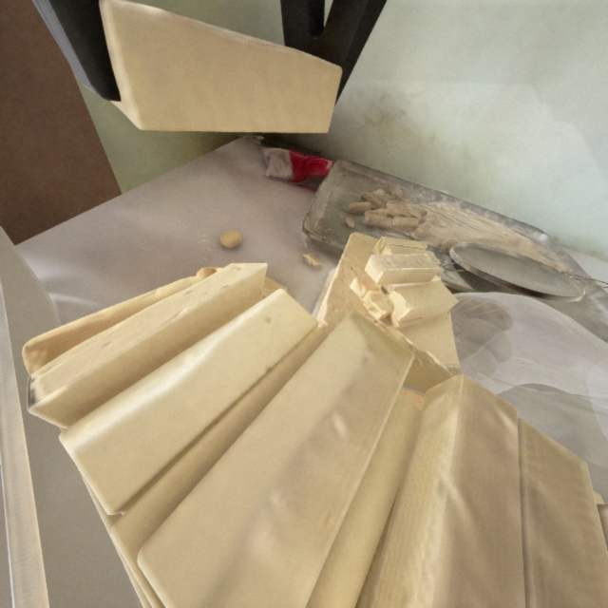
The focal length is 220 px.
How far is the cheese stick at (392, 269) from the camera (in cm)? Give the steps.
True size ≈ 5.4 cm
Edge pixels: (365, 270), (439, 268)
Size in pixels = √((439 − 365)² + (270 − 268)²) = 74 px
Depth = focal length × true size ÷ size in pixels = 220 × 5.4 ÷ 74 = 16.1 cm
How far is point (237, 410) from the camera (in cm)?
4.0
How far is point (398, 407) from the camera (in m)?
0.047
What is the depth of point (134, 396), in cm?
3.8
